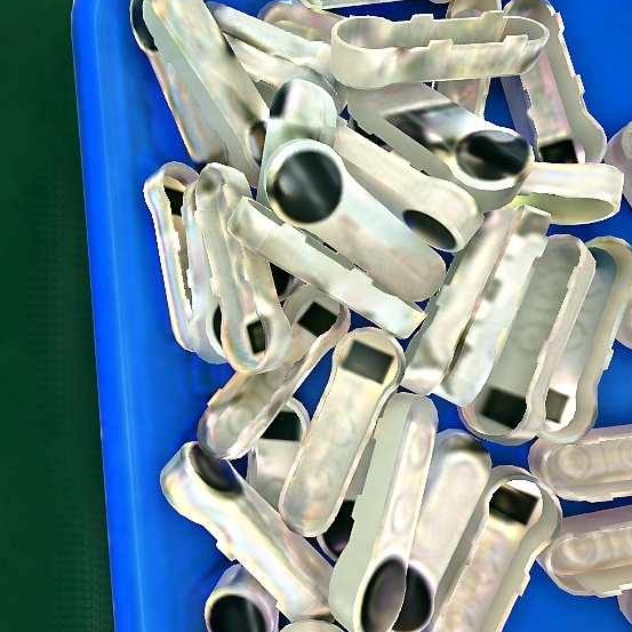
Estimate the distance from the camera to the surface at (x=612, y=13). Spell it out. Ten centimetres.
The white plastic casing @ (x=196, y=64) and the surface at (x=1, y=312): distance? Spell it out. Twelve centimetres.
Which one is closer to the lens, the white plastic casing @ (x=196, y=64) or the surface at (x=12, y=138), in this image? The white plastic casing @ (x=196, y=64).
